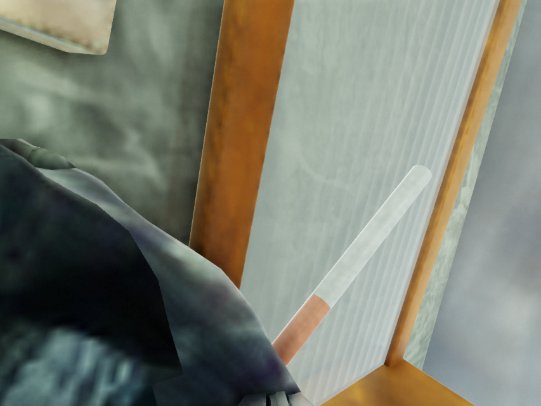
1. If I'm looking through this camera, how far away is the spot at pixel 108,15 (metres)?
About 0.070 metres
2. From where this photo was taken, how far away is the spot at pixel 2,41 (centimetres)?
About 7.9 centimetres
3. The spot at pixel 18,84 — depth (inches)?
About 3.3 inches
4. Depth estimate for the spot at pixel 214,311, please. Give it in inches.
About 3.0 inches
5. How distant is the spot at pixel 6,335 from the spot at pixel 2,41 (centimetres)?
About 6.3 centimetres
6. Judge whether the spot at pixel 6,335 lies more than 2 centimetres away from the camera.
Yes
